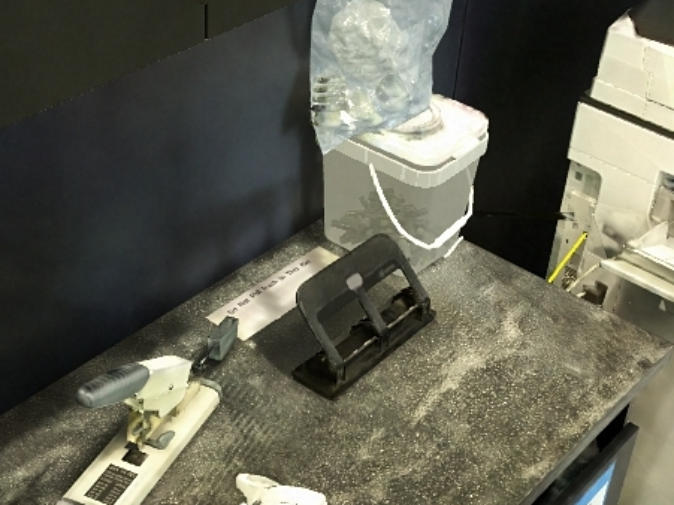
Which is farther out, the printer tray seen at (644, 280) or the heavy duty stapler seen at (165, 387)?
The printer tray.
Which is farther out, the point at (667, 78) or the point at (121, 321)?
The point at (667, 78).
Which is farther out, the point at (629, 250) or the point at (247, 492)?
The point at (629, 250).
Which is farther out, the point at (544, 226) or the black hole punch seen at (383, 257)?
The point at (544, 226).
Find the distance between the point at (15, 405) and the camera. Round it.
1.7 meters.
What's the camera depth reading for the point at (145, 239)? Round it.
Maybe 1.8 meters.
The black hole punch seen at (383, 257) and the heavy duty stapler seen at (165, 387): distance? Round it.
roughly 0.4 meters
